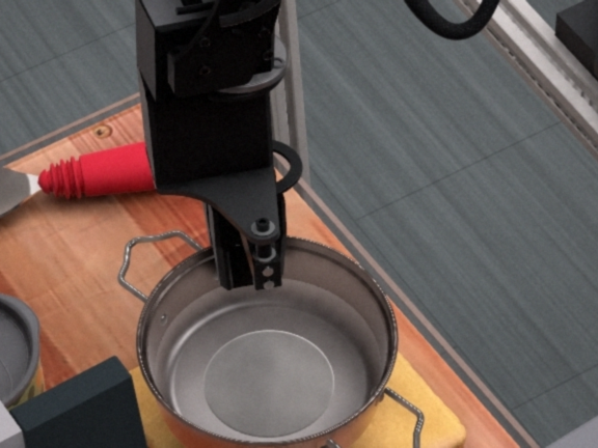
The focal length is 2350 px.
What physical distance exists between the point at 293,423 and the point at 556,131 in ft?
3.927

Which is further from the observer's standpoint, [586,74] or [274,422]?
[586,74]

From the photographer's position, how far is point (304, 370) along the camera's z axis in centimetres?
95.5

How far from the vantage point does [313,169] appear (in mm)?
2079

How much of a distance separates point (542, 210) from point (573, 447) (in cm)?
143.2

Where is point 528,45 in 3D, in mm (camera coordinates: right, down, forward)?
(108, -84, 1106)

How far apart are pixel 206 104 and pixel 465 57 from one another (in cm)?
130.0

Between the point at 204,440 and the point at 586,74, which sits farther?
the point at 586,74

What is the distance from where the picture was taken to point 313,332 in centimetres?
96.7

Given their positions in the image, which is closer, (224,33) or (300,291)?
(224,33)

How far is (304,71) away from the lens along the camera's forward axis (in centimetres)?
215.7

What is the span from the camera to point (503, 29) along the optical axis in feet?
3.653

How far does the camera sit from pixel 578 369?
1.932 metres

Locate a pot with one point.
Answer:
(260,380)

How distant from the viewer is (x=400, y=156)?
2088 mm

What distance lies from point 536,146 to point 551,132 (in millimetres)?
23

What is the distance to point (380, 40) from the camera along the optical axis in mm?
2180

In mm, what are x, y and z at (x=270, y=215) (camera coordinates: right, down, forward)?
(-11, -3, 893)
